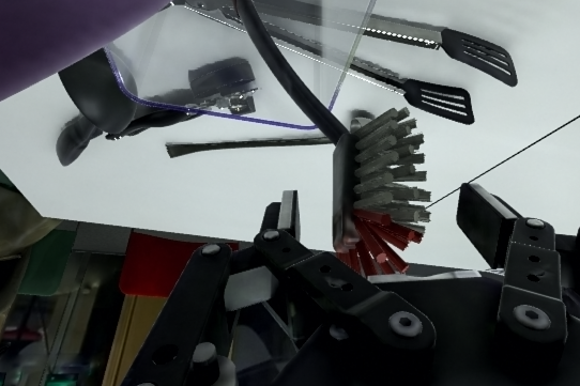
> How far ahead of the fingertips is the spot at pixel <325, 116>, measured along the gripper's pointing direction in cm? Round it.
2 cm in the pointing direction.
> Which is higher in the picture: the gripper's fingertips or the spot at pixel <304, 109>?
In the picture, the spot at pixel <304, 109> appears higher than the gripper's fingertips.
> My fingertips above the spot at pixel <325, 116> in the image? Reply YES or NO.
NO.
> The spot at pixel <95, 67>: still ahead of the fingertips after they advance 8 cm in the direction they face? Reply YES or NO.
YES.
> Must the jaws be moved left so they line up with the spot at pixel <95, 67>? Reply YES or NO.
YES.
